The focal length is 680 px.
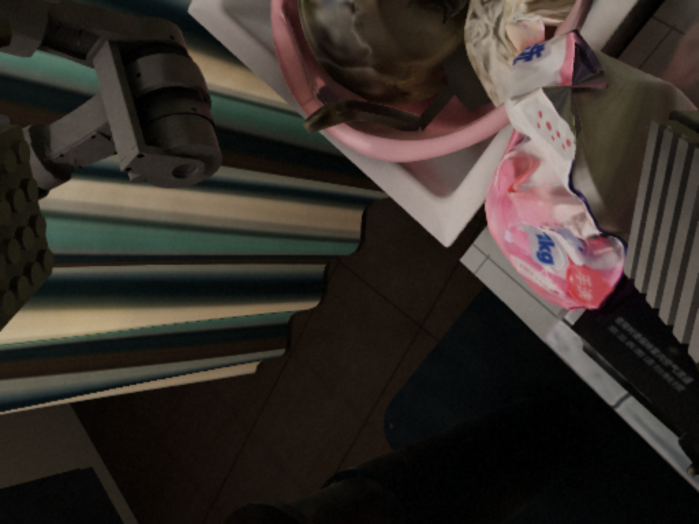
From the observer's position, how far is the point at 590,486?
118.6 centimetres

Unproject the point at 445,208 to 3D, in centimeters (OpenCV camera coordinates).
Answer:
(9.9, -5.6, 70.2)

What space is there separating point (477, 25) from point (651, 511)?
0.876 metres

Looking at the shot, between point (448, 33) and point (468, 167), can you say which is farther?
point (468, 167)

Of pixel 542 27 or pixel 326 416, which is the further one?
pixel 326 416

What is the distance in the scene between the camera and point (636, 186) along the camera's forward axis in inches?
21.26

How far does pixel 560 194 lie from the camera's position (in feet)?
1.910

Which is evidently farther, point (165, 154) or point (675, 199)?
point (165, 154)

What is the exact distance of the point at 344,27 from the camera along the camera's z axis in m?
0.757

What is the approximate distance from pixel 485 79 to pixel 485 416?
57.1 cm

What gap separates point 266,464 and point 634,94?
1685mm

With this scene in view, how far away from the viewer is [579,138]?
0.461 m

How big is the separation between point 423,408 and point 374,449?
41.8 cm

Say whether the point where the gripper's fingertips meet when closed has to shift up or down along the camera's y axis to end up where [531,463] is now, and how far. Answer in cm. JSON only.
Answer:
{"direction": "down", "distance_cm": 31.1}

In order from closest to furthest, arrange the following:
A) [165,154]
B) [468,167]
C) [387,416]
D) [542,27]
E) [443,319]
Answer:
[165,154]
[542,27]
[468,167]
[387,416]
[443,319]

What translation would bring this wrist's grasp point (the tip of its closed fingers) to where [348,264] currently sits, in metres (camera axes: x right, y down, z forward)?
(0.000, 0.019, 1.697)

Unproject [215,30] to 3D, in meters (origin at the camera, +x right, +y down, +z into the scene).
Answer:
(-0.173, -0.298, 0.876)

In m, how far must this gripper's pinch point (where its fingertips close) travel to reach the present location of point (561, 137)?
0.398

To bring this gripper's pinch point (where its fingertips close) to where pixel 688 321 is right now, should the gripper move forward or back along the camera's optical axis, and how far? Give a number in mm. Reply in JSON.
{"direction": "back", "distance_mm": 26}

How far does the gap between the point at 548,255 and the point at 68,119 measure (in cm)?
42.7

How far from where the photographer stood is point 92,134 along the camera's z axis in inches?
20.95

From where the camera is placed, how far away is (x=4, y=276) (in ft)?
0.277

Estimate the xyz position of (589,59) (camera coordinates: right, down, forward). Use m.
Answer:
(0.174, -0.147, 0.494)

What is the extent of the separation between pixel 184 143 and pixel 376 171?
29.3 cm

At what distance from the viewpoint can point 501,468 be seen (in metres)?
0.930

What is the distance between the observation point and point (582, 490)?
1.194 meters

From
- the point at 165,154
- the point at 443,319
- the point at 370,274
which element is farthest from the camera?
the point at 370,274
